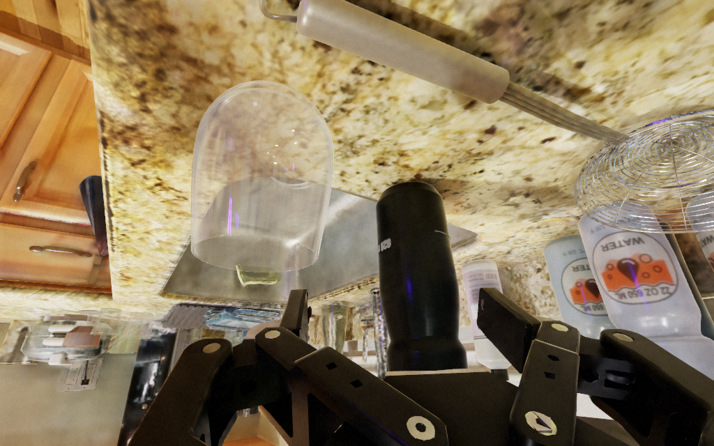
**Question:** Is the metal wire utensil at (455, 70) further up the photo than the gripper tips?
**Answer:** Yes.

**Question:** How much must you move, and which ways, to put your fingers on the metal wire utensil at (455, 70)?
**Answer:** 3.6 centimeters right, then 11.9 centimeters up, then 1.9 centimeters forward.

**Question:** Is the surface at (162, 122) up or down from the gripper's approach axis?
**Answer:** Up.

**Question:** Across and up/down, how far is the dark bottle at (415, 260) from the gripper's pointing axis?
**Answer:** 4.0 centimeters right, then 1.1 centimeters down.

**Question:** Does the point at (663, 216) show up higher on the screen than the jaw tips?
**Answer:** Yes.

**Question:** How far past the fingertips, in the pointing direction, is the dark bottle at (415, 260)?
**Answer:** 9.6 centimeters.

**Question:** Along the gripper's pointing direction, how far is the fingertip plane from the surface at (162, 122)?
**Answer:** 9.0 centimeters.

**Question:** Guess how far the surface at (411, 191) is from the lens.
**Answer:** 29.2 centimeters.

